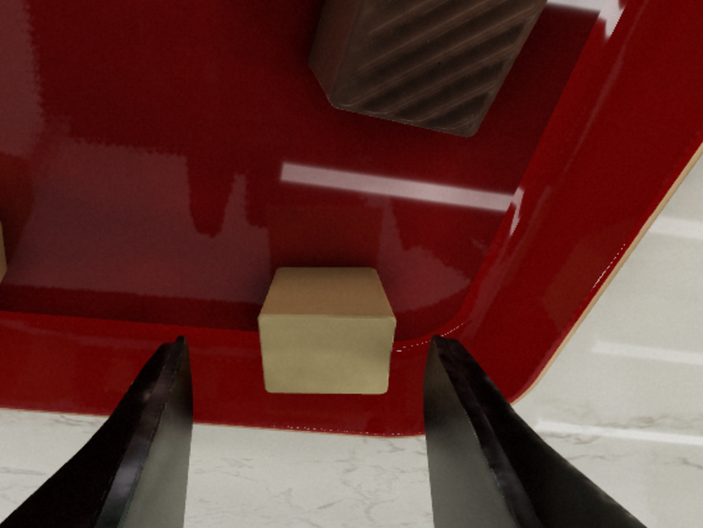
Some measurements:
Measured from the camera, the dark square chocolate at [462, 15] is 3 in away.
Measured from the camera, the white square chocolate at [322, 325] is 5 in away.
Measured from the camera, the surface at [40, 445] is 8 in away.
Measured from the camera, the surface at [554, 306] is 5 in away.
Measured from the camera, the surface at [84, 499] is 3 in away.
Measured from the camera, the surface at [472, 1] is 3 in away.
